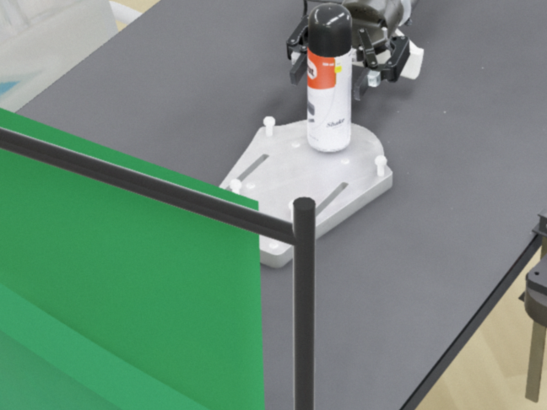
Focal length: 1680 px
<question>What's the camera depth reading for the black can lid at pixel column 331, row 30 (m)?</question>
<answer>It's 1.95 m away.</answer>
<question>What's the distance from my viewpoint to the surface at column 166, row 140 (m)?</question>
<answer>Roughly 2.12 m.</answer>
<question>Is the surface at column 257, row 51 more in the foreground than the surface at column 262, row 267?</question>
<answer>Nope.</answer>
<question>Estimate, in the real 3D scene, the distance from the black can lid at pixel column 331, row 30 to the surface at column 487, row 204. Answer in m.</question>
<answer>The distance is about 0.28 m.</answer>
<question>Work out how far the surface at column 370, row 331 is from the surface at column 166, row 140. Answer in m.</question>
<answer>Best guess: 0.44 m.</answer>
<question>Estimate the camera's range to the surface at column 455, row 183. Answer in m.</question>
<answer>Roughly 2.04 m.</answer>
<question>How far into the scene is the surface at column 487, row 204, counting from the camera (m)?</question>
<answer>The surface at column 487, row 204 sits about 2.01 m away.</answer>
